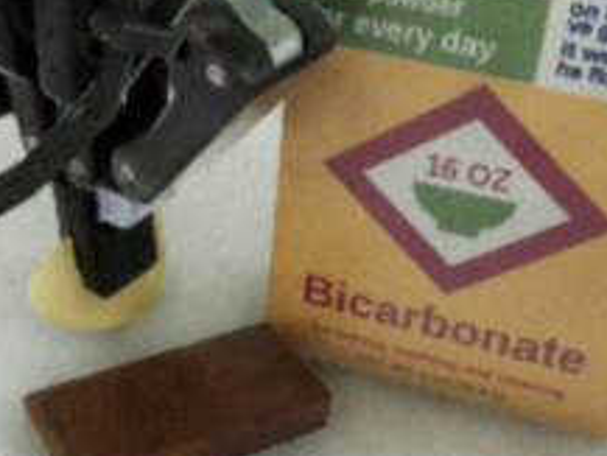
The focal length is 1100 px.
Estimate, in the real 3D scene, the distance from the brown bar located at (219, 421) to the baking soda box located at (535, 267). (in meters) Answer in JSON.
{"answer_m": 0.081}
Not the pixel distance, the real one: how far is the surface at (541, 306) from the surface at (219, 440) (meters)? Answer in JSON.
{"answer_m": 0.081}
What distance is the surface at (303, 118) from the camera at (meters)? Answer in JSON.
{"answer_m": 0.259}
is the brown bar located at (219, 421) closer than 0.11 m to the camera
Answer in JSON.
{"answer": false}
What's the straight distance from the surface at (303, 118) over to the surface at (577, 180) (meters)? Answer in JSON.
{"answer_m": 0.063}
